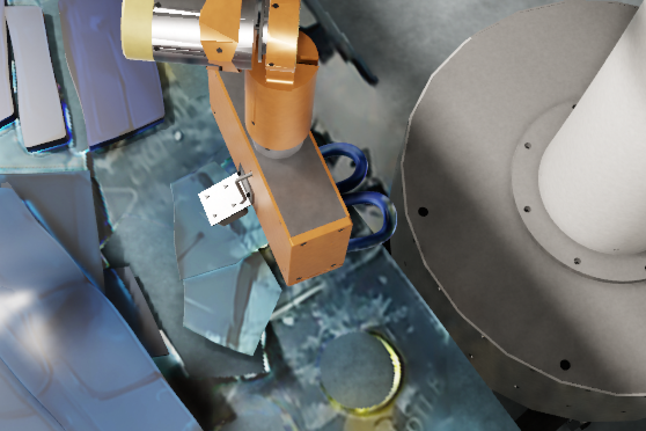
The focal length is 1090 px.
To fit around the grey strip at (36, 126), the fingers should spread 31 millimeters.
The image puts the blue scissors at (382, 198) at a depth of 886 millimeters.
The image puts the grey strip at (36, 126) at a depth of 888 millimeters.
